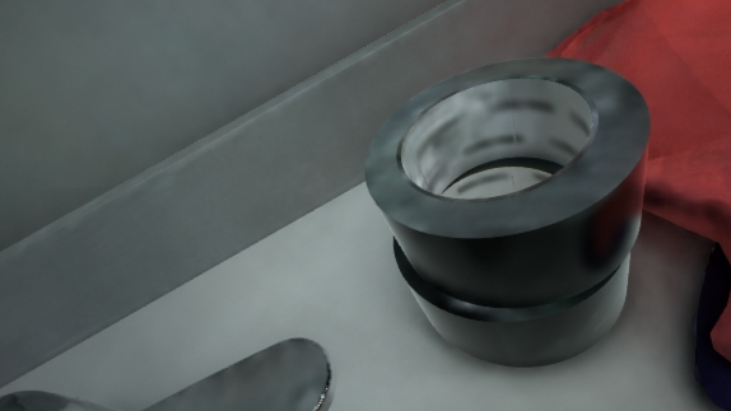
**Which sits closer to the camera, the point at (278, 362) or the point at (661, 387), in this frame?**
The point at (661, 387).

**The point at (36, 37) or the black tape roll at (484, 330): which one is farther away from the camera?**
The point at (36, 37).

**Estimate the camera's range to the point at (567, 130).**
Around 0.178 meters.

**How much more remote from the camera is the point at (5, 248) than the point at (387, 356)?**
Around 0.062 meters.

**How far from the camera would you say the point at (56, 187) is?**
Around 0.268 meters.

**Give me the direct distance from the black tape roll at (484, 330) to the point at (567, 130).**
Around 0.101 meters.

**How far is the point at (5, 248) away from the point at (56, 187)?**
Around 0.066 meters.

